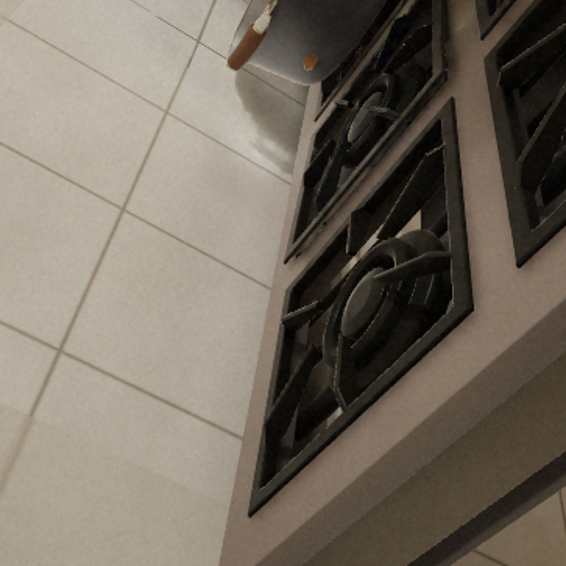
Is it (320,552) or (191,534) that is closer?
(320,552)

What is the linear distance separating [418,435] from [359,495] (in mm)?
80

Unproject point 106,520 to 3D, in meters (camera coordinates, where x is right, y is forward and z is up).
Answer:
(-0.156, 0.782, -0.209)

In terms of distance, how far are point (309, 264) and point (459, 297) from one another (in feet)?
1.22

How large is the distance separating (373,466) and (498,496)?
94 mm

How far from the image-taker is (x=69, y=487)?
2.566 feet

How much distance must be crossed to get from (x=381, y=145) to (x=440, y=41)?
0.13 m

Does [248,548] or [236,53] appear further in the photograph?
[236,53]

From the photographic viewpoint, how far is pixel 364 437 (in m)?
0.65

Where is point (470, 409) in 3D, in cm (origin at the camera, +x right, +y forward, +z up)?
(12.3, 57.0, -8.3)

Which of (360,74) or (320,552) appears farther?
(360,74)

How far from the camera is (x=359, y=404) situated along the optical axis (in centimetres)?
67.5

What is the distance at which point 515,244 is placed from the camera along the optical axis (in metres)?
0.58

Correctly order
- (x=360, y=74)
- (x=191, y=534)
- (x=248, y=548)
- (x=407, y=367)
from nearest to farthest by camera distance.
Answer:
(x=407, y=367), (x=248, y=548), (x=191, y=534), (x=360, y=74)

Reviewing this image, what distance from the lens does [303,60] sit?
1.26m

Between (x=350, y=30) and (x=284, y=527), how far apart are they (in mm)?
756

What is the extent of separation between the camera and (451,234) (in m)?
0.67

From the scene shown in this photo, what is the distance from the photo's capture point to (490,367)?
54.3cm

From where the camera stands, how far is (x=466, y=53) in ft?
2.80

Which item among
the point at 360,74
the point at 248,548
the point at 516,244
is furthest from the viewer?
the point at 360,74

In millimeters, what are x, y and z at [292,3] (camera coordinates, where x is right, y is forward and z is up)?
(13, 1177, 385)

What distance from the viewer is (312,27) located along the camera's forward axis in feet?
3.95

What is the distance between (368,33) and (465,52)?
0.40 meters
